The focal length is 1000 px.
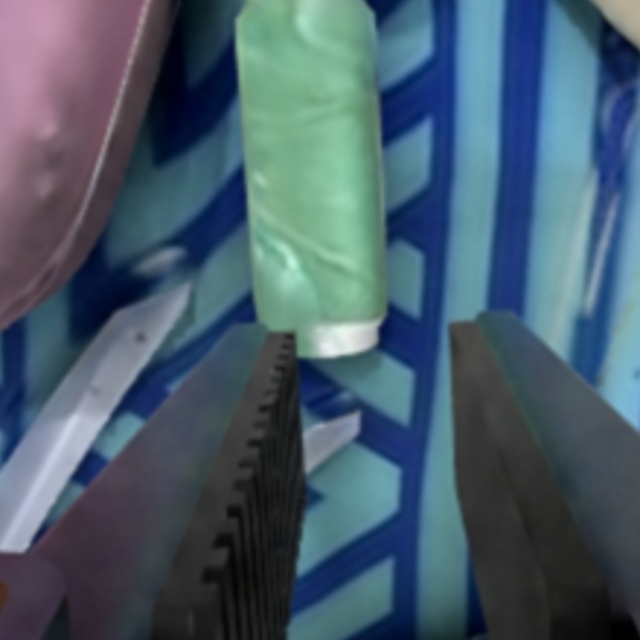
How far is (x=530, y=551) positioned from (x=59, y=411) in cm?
13.5

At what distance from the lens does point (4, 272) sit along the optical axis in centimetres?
13.5

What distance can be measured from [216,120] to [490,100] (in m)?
0.046

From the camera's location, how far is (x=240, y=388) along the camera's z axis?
0.089 m

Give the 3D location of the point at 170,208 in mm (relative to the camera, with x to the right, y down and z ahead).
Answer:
(-26, -20, 173)

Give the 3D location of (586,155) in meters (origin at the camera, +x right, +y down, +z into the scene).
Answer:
(0.044, -0.027, 0.163)

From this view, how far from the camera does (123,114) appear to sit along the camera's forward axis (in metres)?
0.151

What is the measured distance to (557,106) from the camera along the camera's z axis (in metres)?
0.162

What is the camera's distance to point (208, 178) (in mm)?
171

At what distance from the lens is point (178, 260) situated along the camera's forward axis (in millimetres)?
175

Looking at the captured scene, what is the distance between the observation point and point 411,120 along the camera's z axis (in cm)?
16.5

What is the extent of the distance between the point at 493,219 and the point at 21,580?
13.4 cm

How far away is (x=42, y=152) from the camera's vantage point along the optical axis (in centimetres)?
13.0
